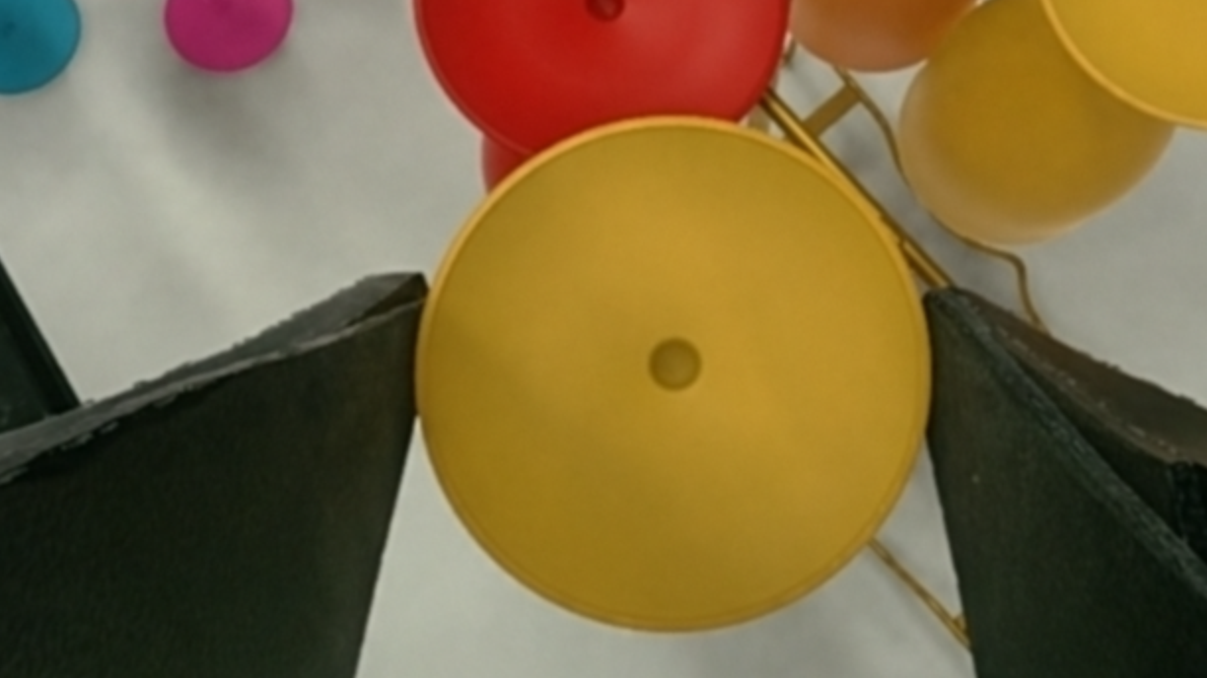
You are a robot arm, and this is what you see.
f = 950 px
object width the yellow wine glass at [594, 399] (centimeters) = 7.5
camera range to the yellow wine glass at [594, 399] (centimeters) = 14.1
